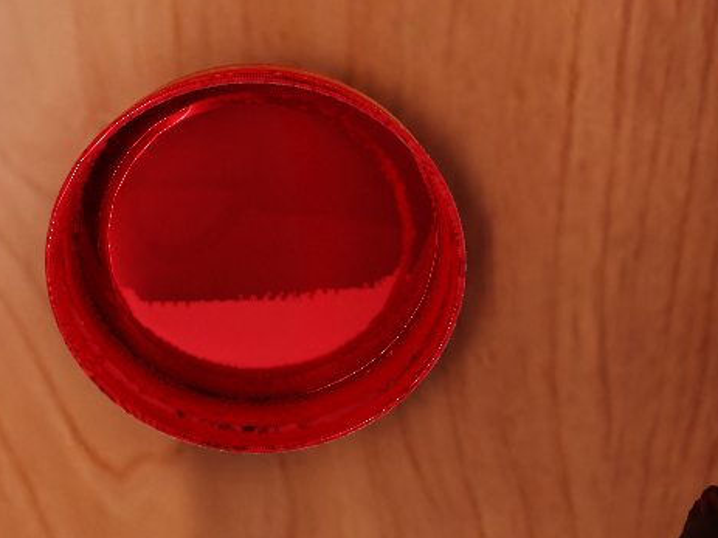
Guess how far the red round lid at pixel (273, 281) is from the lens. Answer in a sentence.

The red round lid at pixel (273, 281) sits 5.9 inches from the camera.

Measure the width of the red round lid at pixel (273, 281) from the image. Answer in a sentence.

Edge to edge, the red round lid at pixel (273, 281) spans 2.6 inches.

